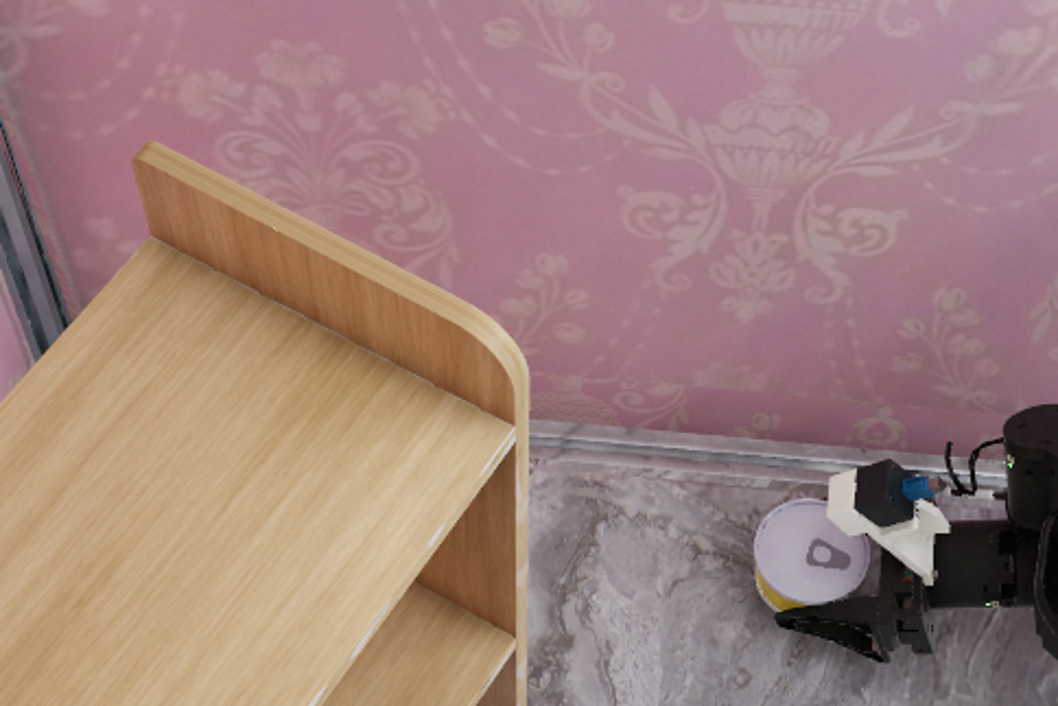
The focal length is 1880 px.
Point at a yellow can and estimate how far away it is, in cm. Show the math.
Location: (820, 571)
Edges: (754, 560), (867, 542)
Size in the image = √((867 - 754)² + (560 - 542)²) = 114 px
Physical size ≈ 7.6 cm
Distance from the camera = focal length · physical size / size in the image = 1880 · 7.6 / 114 = 125.3 cm
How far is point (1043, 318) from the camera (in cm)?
123.9
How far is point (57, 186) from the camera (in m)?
1.205
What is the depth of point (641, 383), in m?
1.345
